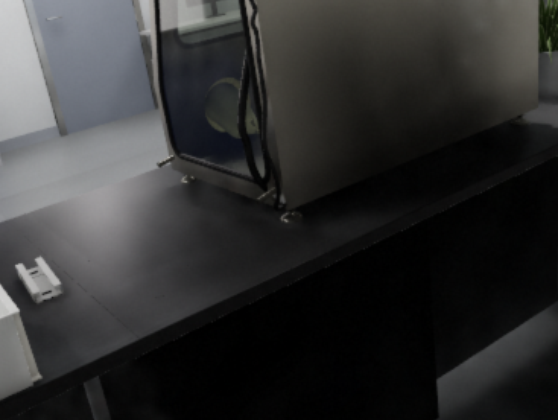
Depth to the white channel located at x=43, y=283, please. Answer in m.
Approximately 1.11 m.
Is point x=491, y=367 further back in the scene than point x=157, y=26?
yep
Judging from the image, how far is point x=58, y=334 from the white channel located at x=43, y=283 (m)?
I get 0.19 m.
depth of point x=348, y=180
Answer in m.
It's about 1.26 m away.
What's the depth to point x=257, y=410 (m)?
Point x=257, y=410 sits about 1.27 m away.
